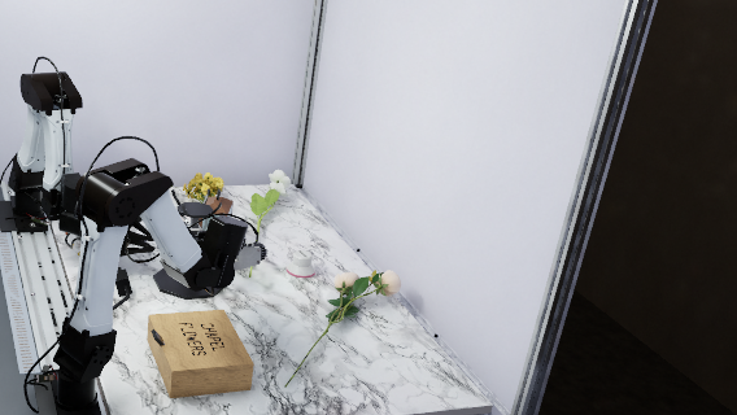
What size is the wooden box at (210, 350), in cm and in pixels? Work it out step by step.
Real size ≈ 16.9 cm
Edges: (154, 357), (244, 347)
Apparent size = √((244 - 154)² + (357 - 347)²) = 91 px
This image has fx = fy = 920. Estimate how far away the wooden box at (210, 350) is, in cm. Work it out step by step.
Distance from the camera = focal length × real size / apparent size = 920 × 16.9 / 91 = 170.9 cm
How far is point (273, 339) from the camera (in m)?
1.863
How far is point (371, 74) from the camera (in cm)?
225.3
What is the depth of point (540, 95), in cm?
164.0
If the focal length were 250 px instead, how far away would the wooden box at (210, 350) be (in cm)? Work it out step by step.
Distance from the camera = focal length × real size / apparent size = 250 × 16.9 / 91 = 46.4 cm
